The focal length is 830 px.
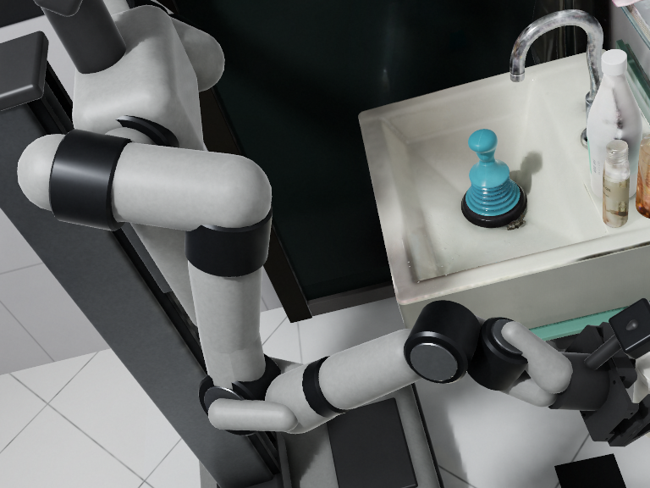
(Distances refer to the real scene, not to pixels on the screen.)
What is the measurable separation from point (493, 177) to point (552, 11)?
0.398m

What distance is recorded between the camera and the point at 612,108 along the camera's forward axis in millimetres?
1018

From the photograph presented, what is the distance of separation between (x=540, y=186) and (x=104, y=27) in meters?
0.690

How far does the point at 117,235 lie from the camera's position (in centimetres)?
105.8

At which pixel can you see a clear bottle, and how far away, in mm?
[611,174], 1031 mm

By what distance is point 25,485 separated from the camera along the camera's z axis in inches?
80.41

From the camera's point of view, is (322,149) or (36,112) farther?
(322,149)

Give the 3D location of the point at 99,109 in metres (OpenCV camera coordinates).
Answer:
(-0.233, -0.139, 0.862)

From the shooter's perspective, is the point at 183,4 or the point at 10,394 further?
the point at 10,394

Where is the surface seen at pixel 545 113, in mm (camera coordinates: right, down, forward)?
(340, -200, 1285)

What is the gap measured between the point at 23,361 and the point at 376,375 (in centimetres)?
167.7

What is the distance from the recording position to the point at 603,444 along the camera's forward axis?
1752 millimetres

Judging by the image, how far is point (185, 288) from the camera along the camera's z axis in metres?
1.087

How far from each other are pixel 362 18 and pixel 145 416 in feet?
3.723

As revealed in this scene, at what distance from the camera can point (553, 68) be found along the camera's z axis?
1329mm

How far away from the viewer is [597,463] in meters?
1.727

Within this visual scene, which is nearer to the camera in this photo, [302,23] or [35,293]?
[302,23]

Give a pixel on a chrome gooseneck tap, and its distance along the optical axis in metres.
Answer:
[522,39], 1.067 metres

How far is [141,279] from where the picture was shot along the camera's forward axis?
3.666 ft

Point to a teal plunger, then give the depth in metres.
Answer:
(493, 211), 1.242 metres
